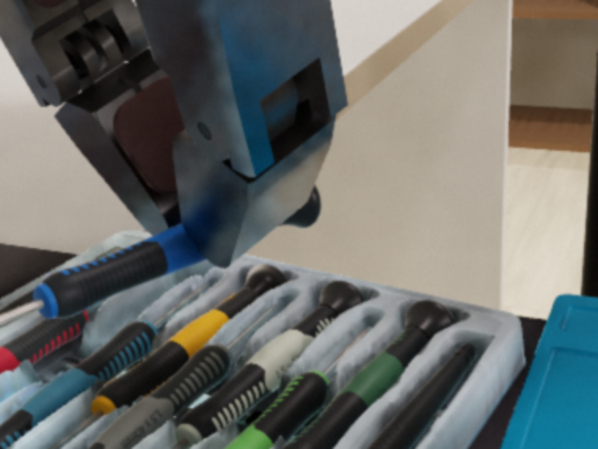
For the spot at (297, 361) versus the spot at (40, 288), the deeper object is the spot at (297, 361).
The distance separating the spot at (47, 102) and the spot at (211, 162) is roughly 82mm.
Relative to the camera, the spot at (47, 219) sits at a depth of 496mm.
